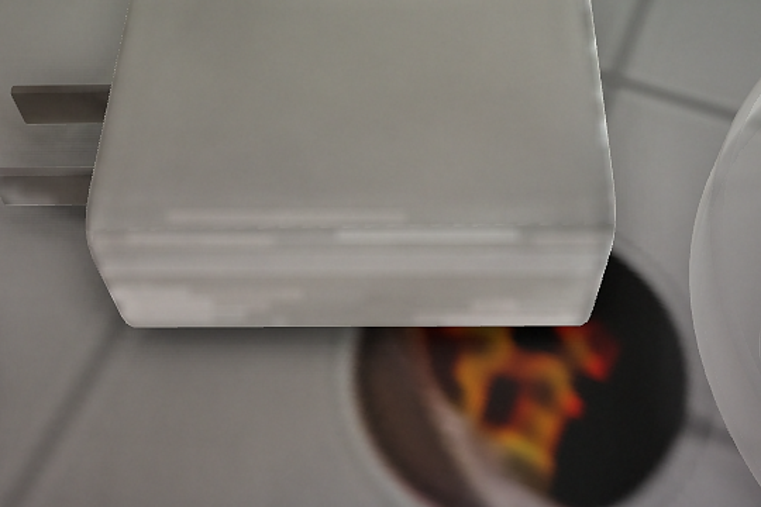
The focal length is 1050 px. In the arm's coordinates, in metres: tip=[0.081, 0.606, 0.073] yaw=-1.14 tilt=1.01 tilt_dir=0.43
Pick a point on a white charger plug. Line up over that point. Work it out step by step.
White charger plug: pixel (236, 207)
Going straight down, the gripper lands at: (374, 425)
Error right in the image ~ -0.014 m
Error up in the image ~ 0.014 m
Image right, in the arm's axes = (cos(yaw), sin(yaw)) = (cos(-1.14), sin(-1.14)) = (0.418, -0.909)
Image up, in the arm's axes = (-sin(yaw), cos(yaw)) = (0.909, 0.418)
Move = error right * image right + error up * image up = -0.014 * (0.418, -0.909) + 0.014 * (0.909, 0.418) = (0.007, 0.019) m
New position = tip + move = (0.081, 0.606) + (0.007, 0.019) = (0.088, 0.625) m
Length of the move = sqrt(0.007**2 + 0.019**2) = 0.02025 m
Already lined up (within 0.02 m)? 0.02025 >= 0.02, so no
